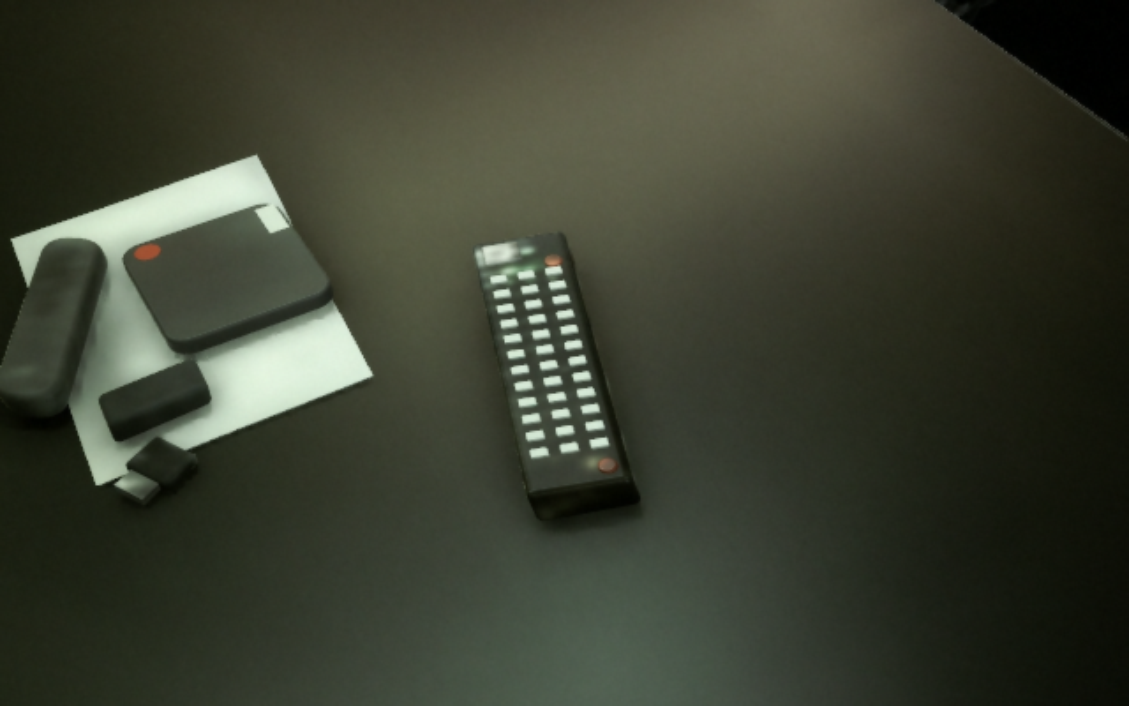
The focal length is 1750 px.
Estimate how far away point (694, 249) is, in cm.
86.3
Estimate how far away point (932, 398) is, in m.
0.780
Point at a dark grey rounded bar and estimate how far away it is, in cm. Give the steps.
Position in the image: (74, 290)
Edges: (17, 316), (86, 337)
Size in the image = sqrt((86 - 17)^2 + (337 - 316)^2) = 72 px
Actual size ≈ 3.5 cm
Distance = focal length * actual size / size in the image = 1750 * 3.5 / 72 = 85.1 cm
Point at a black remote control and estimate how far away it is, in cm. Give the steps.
Position in the image: (551, 309)
Edges: (503, 386), (603, 363)
Size in the image = sqrt((603 - 503)^2 + (386 - 363)^2) = 103 px
Actual size ≈ 4.6 cm
Distance = focal length * actual size / size in the image = 1750 * 4.6 / 103 = 78.2 cm
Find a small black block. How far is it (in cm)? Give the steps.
Position in the image: (179, 392)
Edges: (106, 419), (206, 379)
Size in the image = sqrt((206 - 106)^2 + (419 - 379)^2) = 108 px
Actual size ≈ 4.8 cm
Distance = focal length * actual size / size in the image = 1750 * 4.8 / 108 = 77.8 cm
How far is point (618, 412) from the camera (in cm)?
79.0
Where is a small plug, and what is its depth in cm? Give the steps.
Position in the image: (164, 465)
Edges: (127, 497), (177, 446)
Size in the image = sqrt((177 - 127)^2 + (497 - 446)^2) = 71 px
Actual size ≈ 3.2 cm
Distance = focal length * actual size / size in the image = 1750 * 3.2 / 71 = 78.9 cm
